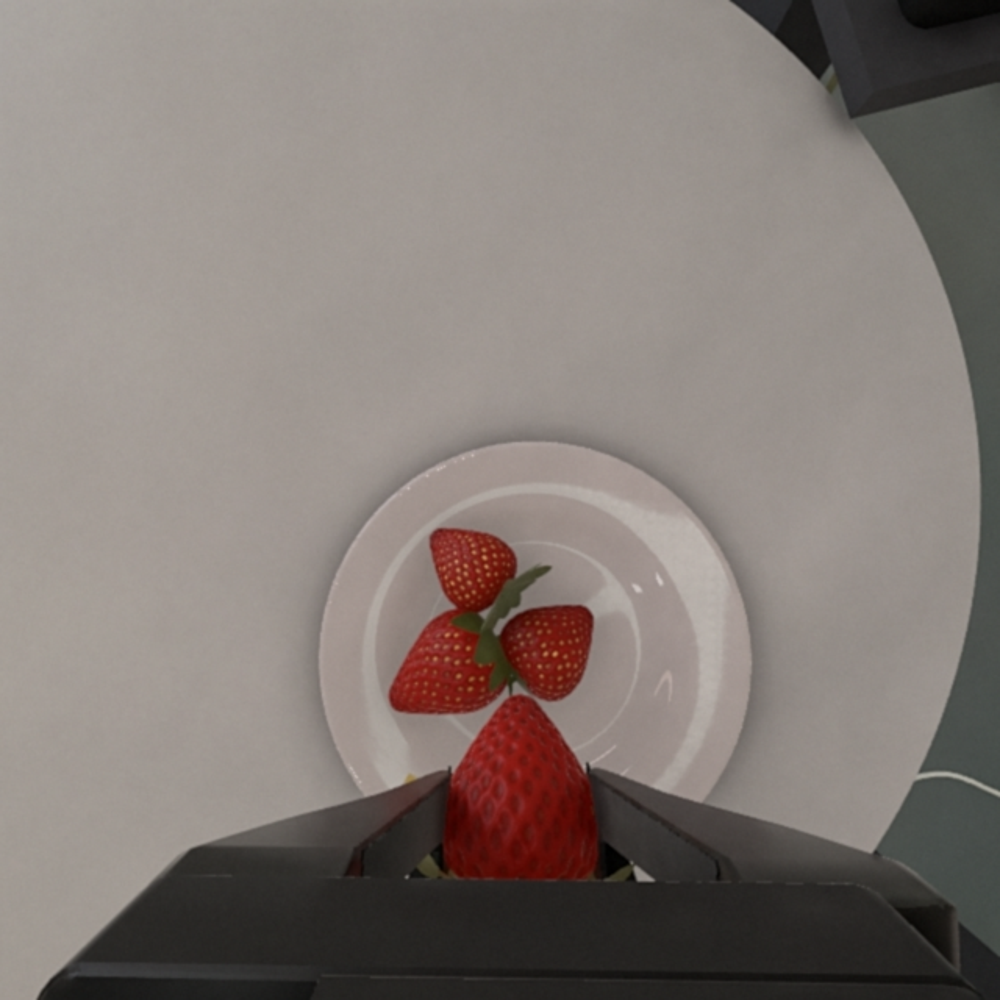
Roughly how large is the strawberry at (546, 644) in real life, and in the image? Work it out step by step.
Real size ~ 3.1 cm
Edge pixels: (546, 606), (546, 701)
Apparent size = 701 - 606 = 95 px
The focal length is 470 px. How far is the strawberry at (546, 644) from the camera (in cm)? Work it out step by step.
Depth = focal length * real size / apparent size = 470 * 3.1 / 95 = 15.3 cm
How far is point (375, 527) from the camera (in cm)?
17.2
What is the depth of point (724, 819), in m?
0.06
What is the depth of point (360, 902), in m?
0.04
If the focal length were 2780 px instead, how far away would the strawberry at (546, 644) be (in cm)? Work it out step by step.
Depth = focal length * real size / apparent size = 2780 * 3.1 / 95 = 90.7 cm
